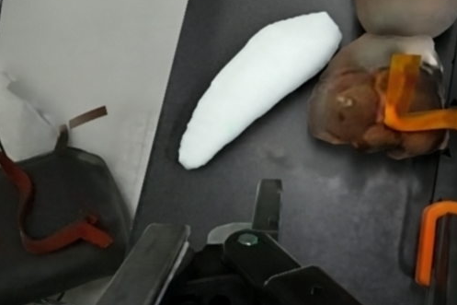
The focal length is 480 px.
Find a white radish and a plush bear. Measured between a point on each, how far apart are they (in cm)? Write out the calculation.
White radish: pixel (274, 48), depth: about 24.4 cm
Plush bear: pixel (373, 82), depth: about 22.8 cm
Gap across the image: about 5.1 cm
Depth gap = 24.4 - 22.8 = 1.6 cm
Straight-line distance = sqrt(gap across the image^2 + depth gap^2) = sqrt(5.1^2 + 1.6^2) = 5.3 cm
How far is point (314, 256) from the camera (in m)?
0.248
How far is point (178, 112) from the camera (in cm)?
26.5
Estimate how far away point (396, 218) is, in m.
0.248
